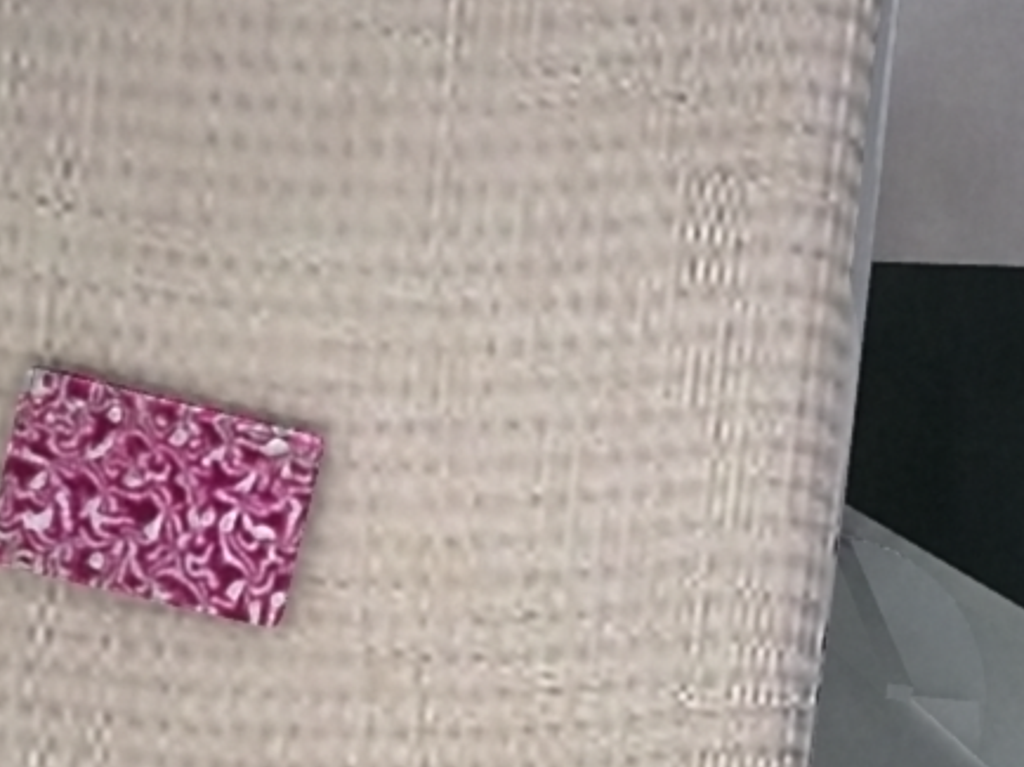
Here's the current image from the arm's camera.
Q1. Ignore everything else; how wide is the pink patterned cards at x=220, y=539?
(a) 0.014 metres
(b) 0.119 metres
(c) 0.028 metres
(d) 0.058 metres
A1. d

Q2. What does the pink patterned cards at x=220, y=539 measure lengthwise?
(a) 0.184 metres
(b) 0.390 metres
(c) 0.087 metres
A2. c

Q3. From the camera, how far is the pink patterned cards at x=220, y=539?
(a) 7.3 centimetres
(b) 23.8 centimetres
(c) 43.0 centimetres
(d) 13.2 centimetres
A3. c

